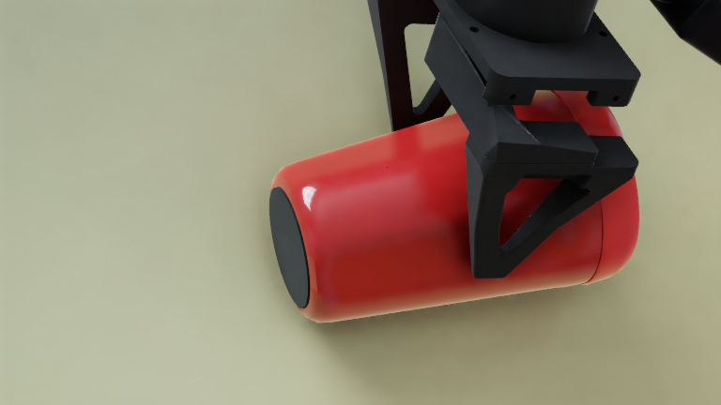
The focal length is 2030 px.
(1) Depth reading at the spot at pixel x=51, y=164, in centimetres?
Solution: 85.1cm.
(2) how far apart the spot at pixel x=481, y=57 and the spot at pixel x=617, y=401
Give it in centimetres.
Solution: 20.9cm.
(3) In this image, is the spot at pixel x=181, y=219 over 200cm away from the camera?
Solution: Nope.
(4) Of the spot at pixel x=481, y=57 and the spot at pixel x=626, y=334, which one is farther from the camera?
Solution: The spot at pixel x=626, y=334.
